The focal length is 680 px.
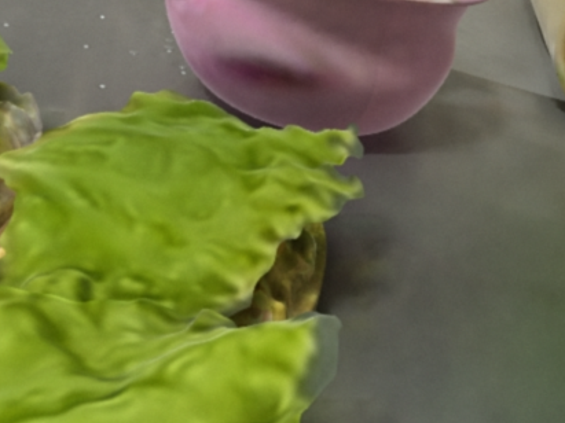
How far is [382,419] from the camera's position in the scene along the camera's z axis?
0.645 ft

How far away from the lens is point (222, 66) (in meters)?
0.304

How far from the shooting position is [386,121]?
0.320 metres

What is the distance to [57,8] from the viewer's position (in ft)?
1.304

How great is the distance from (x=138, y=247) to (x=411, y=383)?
0.091 meters

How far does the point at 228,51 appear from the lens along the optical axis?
29.6 cm

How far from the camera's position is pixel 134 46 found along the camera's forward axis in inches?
14.92

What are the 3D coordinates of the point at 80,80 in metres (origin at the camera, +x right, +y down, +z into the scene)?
(-0.085, -0.057, 0.338)

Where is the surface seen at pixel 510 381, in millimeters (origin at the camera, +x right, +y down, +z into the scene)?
(77, 58, 216)

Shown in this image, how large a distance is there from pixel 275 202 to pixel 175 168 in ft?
0.101

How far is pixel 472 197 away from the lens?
0.314 m

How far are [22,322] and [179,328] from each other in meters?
0.033

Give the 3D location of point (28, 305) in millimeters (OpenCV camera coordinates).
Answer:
(-52, 21, 161)

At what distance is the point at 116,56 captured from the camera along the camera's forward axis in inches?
14.34

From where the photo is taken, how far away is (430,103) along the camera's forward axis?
1.297 ft
